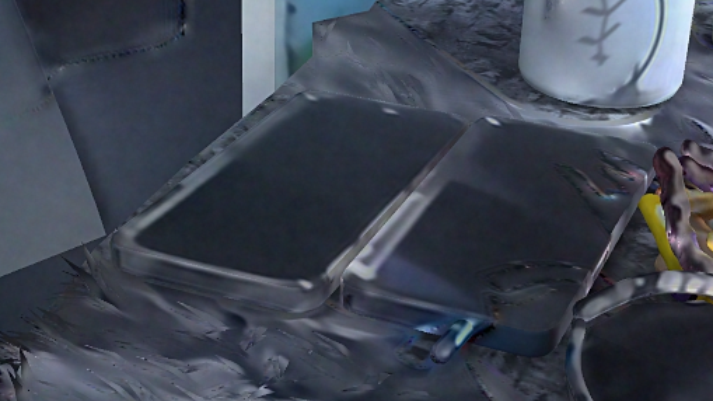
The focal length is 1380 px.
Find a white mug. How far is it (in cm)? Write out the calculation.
Pixel: (584, 31)
Opposite edges: (523, 4), (693, 9)
Span in the image = √((693 - 523)² + (9 - 4)²) = 170 px
Actual span ≈ 7.6 cm
Depth = focal length · actual span / span in the image = 1380 · 7.6 / 170 = 61.7 cm
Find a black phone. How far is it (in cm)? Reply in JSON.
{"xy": [450, 274], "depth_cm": 46.9}
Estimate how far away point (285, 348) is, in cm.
44.6
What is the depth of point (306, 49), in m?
0.990
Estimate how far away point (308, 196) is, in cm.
51.3
